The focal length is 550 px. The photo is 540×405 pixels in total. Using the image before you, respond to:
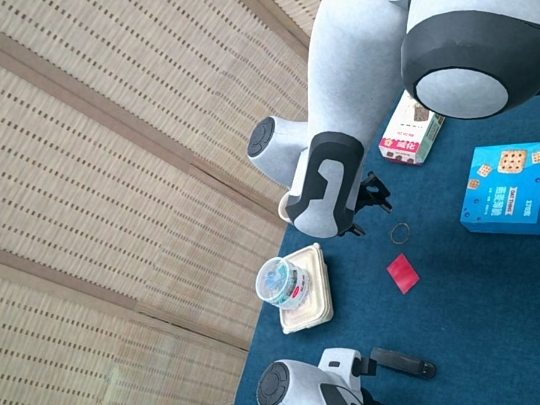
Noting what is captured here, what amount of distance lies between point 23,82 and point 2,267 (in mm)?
486

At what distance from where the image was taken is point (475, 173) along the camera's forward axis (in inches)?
42.03

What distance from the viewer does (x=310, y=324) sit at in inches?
45.85

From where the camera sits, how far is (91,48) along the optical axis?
54.90 inches

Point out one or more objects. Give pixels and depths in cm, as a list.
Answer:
- dark grey stapler (379, 353): 105.6 cm
- blue cookie box (524, 186): 99.3 cm
- clear plastic jar (299, 279): 116.2 cm
- red rectangle (410, 277): 112.0 cm

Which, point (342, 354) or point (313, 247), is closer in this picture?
point (342, 354)

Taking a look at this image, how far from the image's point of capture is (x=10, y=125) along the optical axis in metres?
1.354

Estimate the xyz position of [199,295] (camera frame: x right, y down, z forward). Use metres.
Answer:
(-0.237, 0.315, 1.846)

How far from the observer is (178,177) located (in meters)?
1.679

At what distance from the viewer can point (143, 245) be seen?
1.670 metres

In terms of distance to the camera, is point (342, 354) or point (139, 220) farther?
point (139, 220)

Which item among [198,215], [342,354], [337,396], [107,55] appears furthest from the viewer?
[198,215]

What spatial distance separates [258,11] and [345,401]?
1.156m

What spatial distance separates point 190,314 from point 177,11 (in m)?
0.968

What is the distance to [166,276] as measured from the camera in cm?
174.9

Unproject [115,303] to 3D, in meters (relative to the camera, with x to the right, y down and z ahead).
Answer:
(-0.471, 0.308, 1.661)

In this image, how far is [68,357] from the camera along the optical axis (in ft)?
5.117

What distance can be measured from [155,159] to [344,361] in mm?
937
